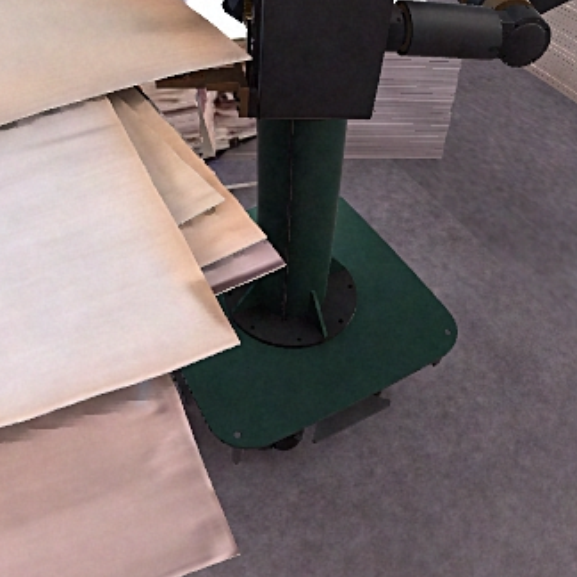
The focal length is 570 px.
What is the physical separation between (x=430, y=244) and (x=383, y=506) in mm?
736

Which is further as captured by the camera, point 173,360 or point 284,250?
point 284,250

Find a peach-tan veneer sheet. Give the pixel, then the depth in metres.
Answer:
(230, 232), 0.249 metres

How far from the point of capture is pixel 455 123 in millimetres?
1933

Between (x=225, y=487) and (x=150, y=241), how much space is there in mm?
913

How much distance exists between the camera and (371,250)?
1.155 meters

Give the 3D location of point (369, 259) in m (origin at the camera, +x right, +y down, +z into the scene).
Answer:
(0.164, -0.057, 1.138)

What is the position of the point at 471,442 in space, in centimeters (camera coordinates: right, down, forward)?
(40.0, 31.9, 114.4)

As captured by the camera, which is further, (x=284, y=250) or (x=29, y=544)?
(x=284, y=250)

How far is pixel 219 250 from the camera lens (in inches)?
9.54

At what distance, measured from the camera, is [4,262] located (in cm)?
21.5

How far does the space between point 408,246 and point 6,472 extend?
55.37 inches

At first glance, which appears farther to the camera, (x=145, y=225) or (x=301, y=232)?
(x=301, y=232)

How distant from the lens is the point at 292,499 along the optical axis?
3.416ft

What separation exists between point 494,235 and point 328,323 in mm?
785

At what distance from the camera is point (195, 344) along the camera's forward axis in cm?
20.4

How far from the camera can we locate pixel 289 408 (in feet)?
2.966

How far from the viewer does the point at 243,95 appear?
0.385 metres
